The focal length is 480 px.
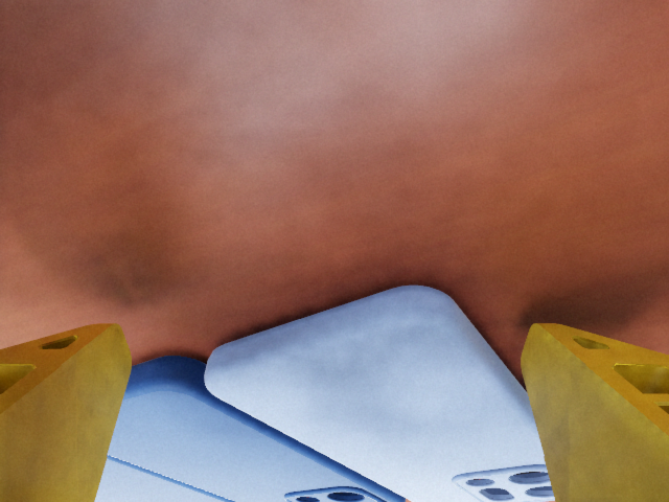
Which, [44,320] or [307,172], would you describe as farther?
[44,320]

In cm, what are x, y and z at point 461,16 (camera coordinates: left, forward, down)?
(-1.7, 6.3, -3.1)

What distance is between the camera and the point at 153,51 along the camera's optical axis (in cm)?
6.9

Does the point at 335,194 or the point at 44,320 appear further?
the point at 44,320

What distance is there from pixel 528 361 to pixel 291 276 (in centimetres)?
5.8

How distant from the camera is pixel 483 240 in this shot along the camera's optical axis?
95mm

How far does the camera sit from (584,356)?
90 millimetres

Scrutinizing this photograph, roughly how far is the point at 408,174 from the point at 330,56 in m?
0.03

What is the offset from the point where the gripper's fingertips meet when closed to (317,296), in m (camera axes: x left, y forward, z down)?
(0.002, 0.002, -0.010)

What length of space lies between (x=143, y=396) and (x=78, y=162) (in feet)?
0.25

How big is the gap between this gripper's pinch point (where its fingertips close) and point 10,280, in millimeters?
76

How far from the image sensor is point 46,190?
0.298 feet

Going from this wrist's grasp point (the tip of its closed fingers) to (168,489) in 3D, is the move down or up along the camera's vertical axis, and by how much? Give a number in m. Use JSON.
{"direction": "down", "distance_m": 0.086}

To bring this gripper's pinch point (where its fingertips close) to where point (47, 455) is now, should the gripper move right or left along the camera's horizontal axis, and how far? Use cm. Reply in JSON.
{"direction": "left", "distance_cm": 4.8}

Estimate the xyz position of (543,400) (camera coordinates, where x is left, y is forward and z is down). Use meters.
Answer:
(-0.045, 0.104, 0.032)

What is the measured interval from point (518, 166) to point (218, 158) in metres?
0.05

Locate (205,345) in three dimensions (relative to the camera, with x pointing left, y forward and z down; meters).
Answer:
(0.036, 0.134, 0.026)

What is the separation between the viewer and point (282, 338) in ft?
0.38

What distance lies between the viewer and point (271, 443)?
161 millimetres

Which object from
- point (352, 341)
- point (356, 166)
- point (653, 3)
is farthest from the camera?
point (352, 341)

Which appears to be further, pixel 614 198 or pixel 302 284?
pixel 302 284

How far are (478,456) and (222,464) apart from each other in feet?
0.31

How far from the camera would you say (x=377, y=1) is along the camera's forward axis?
0.06 m

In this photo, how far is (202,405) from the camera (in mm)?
139

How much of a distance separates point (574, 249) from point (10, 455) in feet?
0.35

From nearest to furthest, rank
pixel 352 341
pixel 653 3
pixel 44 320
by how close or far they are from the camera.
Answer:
pixel 653 3 < pixel 352 341 < pixel 44 320

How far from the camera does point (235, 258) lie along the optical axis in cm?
10.4
